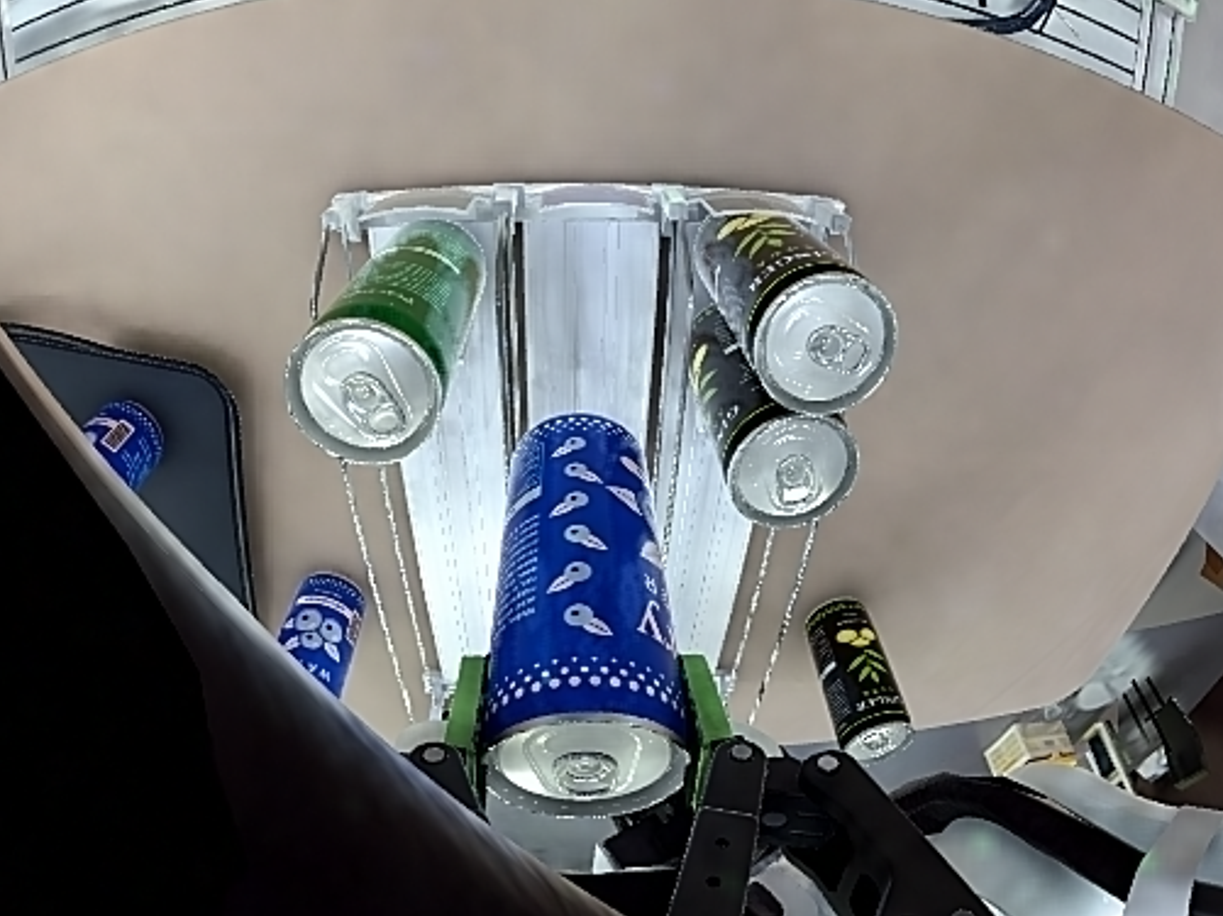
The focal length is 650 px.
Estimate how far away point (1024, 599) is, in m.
0.46
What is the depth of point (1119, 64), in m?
0.32
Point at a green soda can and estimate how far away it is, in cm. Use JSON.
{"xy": [396, 306], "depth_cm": 19.4}
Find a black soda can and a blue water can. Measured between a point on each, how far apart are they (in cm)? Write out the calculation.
Black soda can: at (858, 704), depth ~ 37.4 cm
Blue water can: at (574, 636), depth ~ 15.1 cm
Gap across the image ~ 21.9 cm
Depth gap = 37.4 - 15.1 = 22.3 cm
Distance = sqrt(gap across the image**2 + depth gap**2) = sqrt(21.9**2 + 22.3**2) = 31.3 cm
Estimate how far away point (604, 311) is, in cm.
31.6
